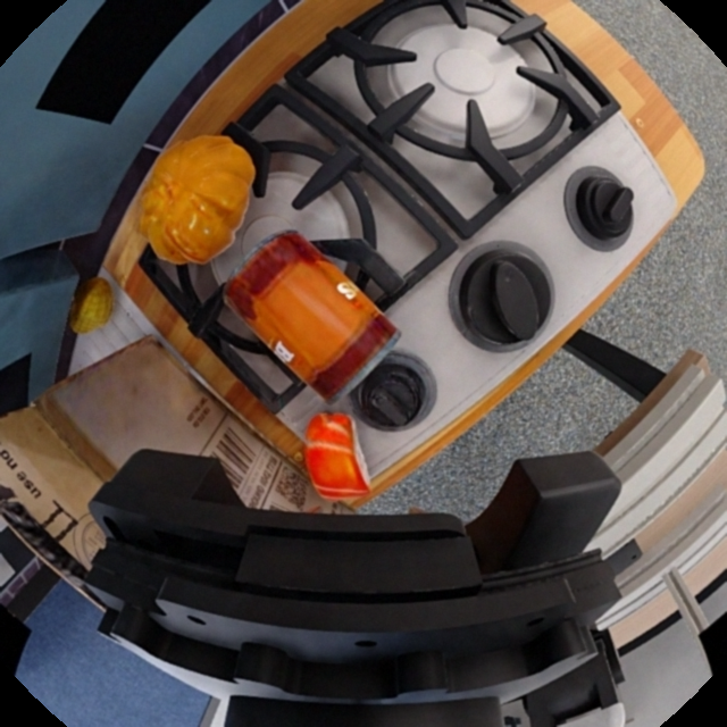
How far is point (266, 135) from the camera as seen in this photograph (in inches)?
5.64

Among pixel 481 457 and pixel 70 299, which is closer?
pixel 70 299

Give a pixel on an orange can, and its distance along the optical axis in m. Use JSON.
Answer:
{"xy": [349, 349], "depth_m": 0.114}

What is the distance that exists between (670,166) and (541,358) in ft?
0.583

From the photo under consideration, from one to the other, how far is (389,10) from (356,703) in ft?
0.816

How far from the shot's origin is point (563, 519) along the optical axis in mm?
43

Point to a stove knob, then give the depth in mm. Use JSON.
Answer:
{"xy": [514, 315], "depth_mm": 138}

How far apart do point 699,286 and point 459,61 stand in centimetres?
105.1

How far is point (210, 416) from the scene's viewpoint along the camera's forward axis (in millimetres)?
198

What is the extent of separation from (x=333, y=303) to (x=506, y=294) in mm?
79

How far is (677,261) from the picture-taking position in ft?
1.843

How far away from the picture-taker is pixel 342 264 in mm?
160

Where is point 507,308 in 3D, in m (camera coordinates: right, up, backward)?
(0.066, 0.025, -0.137)

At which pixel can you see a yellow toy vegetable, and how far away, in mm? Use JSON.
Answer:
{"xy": [91, 297], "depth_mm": 169}

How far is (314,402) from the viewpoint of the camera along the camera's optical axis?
190 millimetres

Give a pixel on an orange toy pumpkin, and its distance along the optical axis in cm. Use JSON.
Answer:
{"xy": [203, 220], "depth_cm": 11.2}

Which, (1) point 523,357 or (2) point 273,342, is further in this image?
(1) point 523,357

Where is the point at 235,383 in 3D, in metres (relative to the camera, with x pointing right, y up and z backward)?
(-0.087, -0.014, -0.208)

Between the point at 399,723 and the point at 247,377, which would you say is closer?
the point at 399,723

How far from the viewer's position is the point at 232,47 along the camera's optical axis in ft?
0.400

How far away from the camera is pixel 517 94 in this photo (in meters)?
0.114
